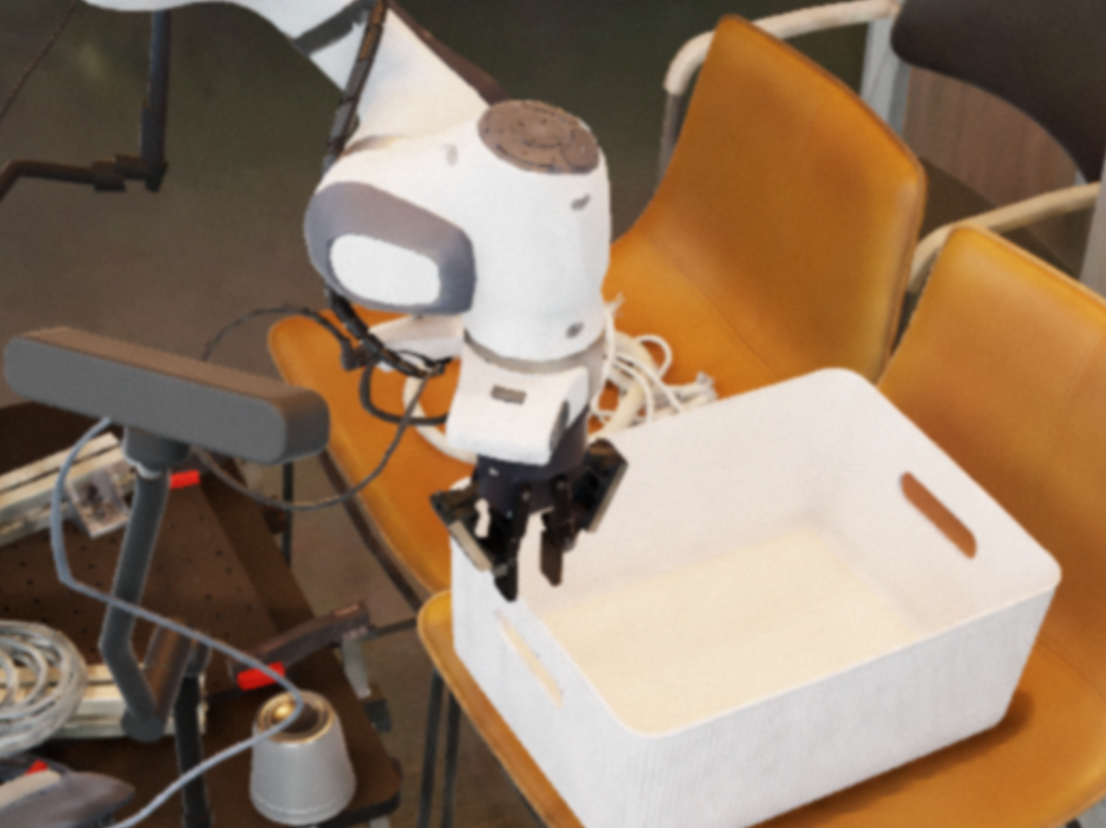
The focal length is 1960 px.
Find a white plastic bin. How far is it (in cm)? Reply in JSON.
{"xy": [636, 687], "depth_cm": 154.7}
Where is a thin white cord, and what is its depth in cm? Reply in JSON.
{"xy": [615, 360], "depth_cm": 188.8}
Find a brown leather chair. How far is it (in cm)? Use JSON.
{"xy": [1038, 433], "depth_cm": 155.7}
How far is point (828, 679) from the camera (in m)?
1.355
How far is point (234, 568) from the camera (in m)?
1.624
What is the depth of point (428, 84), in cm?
119.1
